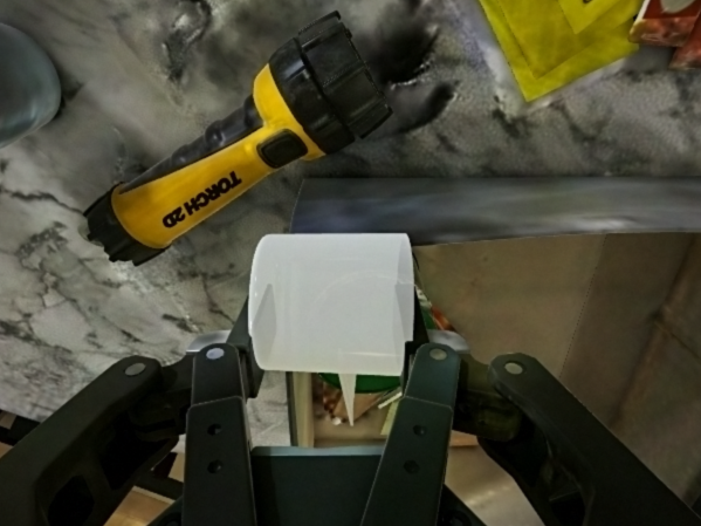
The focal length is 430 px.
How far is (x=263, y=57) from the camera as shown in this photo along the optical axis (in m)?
0.28

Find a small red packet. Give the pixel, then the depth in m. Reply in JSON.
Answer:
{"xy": [681, 5], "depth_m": 0.258}

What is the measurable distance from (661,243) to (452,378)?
324 millimetres

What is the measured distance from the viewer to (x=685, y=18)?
0.858 ft

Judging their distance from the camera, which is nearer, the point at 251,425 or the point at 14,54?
the point at 14,54

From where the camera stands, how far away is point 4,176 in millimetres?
306

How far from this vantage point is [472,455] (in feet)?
1.37

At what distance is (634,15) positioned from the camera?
269mm

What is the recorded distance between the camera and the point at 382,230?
0.723 ft

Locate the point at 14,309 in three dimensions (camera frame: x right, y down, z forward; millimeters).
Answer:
(-276, 39, 357)

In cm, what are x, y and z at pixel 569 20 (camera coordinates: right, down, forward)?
(13.6, -15.0, 26.6)

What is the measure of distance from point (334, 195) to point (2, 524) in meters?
0.23

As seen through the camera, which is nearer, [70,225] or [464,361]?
[464,361]

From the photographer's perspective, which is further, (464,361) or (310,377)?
(310,377)

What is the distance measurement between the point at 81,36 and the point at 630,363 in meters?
0.50

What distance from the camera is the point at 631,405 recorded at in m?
0.40

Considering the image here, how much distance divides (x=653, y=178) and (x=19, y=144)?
1.460 feet

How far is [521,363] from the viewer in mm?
110
